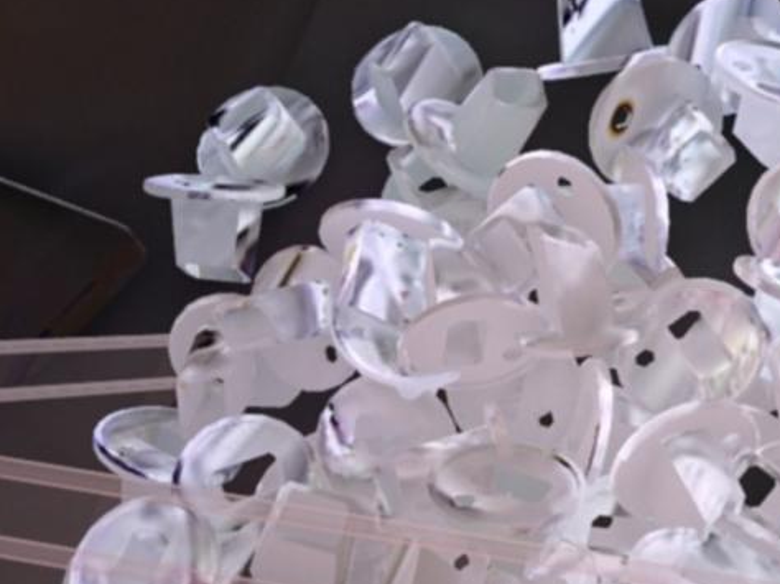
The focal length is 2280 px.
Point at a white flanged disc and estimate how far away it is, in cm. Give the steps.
Position in the image: (687, 130)
Endpoints: (639, 62), (673, 195)
Apparent span = sqrt((673 - 639)^2 + (195 - 62)^2) = 137 px
Actual span: about 3.3 cm
Depth = focal length * actual span / apparent span = 2280 * 3.3 / 137 = 54.9 cm
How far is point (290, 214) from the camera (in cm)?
56.3
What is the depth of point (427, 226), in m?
0.504
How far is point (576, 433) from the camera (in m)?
0.505
